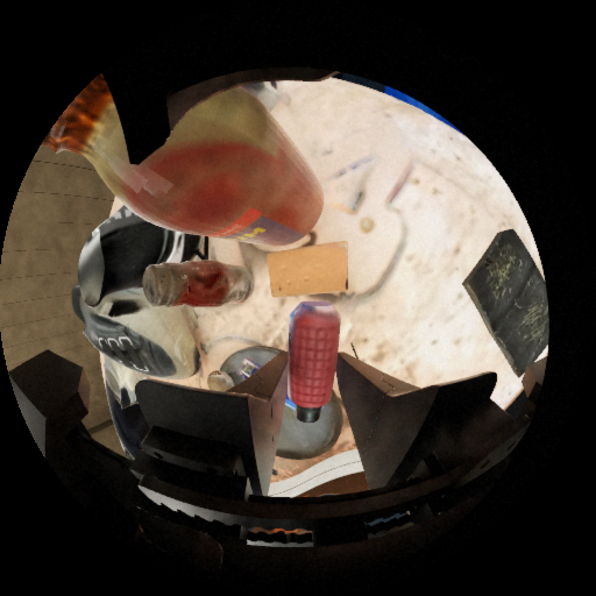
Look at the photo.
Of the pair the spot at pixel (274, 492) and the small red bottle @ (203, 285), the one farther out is the spot at pixel (274, 492).
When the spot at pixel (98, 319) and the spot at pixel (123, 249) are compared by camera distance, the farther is the spot at pixel (98, 319).
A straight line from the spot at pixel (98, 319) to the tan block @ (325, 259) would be 10.5 in long.
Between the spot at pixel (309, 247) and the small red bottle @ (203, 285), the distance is 3.0 in.
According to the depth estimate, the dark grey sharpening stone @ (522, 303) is 3.5 in from the camera.
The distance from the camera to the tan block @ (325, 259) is 5.5 in.
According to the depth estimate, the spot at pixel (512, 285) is 3.6 in from the camera.
